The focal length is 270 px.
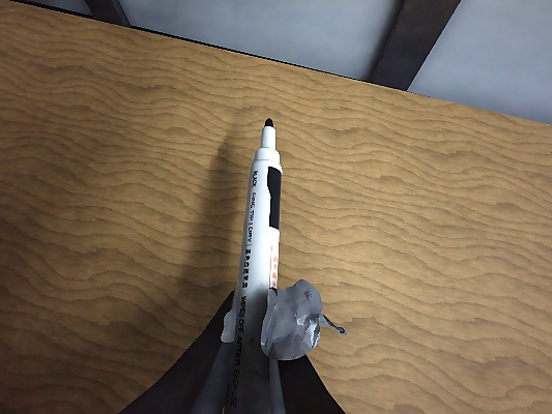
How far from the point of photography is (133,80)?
0.180 meters

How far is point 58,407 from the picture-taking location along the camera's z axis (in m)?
0.112

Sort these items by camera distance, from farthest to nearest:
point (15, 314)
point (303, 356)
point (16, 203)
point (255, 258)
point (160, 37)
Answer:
1. point (160, 37)
2. point (16, 203)
3. point (15, 314)
4. point (255, 258)
5. point (303, 356)

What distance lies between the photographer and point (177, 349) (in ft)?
0.394

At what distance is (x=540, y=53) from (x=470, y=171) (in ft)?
0.360

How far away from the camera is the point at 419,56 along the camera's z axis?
199mm

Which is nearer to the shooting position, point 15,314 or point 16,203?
point 15,314

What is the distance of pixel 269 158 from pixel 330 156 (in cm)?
5.3

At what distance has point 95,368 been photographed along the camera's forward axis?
4.62 inches

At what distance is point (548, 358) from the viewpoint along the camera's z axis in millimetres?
119

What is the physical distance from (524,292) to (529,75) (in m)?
0.165

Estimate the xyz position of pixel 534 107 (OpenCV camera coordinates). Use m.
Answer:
(0.208, -0.080, 0.217)

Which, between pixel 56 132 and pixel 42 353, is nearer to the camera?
pixel 42 353

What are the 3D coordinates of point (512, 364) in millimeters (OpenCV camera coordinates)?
(103, 69, 118)

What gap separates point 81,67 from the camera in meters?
0.184

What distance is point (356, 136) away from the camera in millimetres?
164

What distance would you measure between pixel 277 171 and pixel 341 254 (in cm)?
5.4
